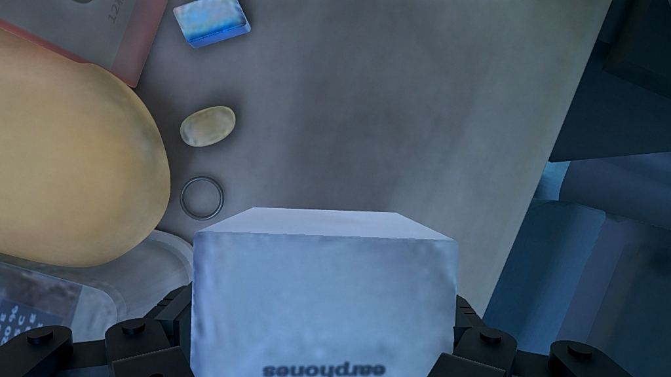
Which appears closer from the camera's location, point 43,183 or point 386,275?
point 386,275

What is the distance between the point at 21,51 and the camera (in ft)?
0.624

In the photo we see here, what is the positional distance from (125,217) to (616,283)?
1.341 feet

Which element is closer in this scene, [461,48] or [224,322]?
[224,322]

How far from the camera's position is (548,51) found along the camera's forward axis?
0.250m

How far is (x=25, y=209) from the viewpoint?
180mm

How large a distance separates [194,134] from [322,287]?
15.4cm

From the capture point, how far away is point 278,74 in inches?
9.96

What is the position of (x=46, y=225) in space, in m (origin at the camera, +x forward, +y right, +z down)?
(0.185, -0.120, 0.015)

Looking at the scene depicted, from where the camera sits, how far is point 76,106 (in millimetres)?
186

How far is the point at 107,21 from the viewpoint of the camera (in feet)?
0.681

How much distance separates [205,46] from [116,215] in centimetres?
11.2

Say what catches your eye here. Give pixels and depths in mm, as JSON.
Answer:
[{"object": "small ring", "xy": [197, 218], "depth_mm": 252}]

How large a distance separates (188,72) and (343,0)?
3.82 inches

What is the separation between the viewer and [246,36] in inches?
9.97

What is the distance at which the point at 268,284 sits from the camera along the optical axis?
0.111 meters

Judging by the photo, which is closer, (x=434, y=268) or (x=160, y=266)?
(x=434, y=268)

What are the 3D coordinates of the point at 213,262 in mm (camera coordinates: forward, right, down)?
(110, -30, 18)
